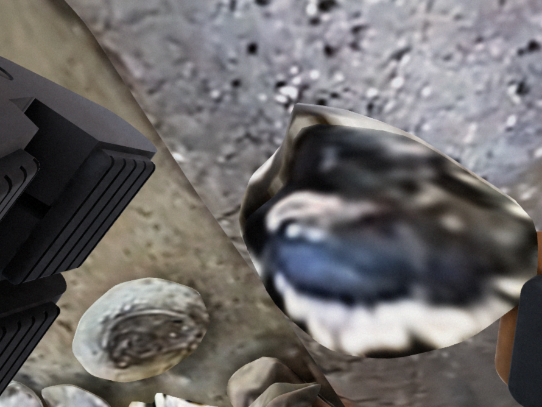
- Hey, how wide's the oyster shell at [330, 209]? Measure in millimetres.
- 45 mm.
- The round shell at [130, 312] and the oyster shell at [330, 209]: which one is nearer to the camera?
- The oyster shell.
